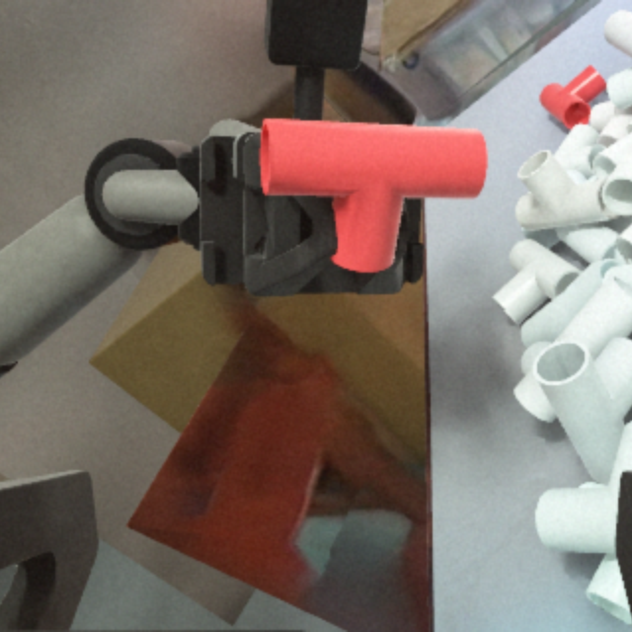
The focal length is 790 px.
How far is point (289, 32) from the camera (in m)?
0.343
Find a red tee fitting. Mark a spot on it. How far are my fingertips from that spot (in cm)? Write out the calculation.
Where the fingertips would meet: at (356, 509), depth ≈ 12.6 cm
Red tee fitting: at (342, 160), depth ≈ 25.0 cm
Forward = object depth - fingertip depth = 25.0 - 12.6 = 12.4 cm
Right of the fingertips ≈ -1.2 cm
Down from the fingertips ≈ -7.9 cm
Straight-line distance = √(forward² + right² + down²) = √(12.4² + (-1.2)² + (-7.9)²) = 14.8 cm
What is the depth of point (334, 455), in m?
1.153
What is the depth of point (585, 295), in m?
0.408
